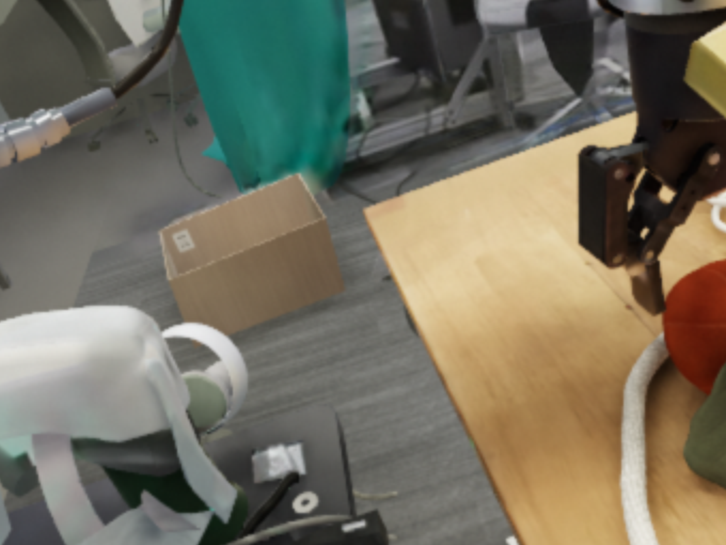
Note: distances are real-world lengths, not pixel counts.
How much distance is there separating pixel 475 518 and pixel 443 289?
39.95 inches

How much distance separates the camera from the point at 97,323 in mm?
528

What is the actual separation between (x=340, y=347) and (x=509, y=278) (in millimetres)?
1524

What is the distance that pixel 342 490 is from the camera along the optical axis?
66.1 centimetres

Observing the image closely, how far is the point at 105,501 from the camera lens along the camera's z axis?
0.741 meters

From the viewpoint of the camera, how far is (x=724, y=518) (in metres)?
0.420

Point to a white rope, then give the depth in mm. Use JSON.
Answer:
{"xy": [637, 383], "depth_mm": 499}

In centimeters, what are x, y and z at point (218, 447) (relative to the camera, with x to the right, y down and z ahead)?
(-13.2, 16.1, 75.4)

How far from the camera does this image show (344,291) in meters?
2.381

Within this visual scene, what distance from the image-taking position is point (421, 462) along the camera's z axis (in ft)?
5.664

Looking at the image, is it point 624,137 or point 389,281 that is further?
point 389,281

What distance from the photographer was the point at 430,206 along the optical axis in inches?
31.43

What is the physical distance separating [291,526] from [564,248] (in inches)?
12.14

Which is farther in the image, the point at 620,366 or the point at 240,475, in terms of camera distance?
the point at 240,475

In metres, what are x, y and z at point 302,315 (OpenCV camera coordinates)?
(-0.174, 0.122, 2.342)

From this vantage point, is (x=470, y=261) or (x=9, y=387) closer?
(x=9, y=387)

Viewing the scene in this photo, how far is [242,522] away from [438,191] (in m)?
0.368

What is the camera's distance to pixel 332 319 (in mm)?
2279
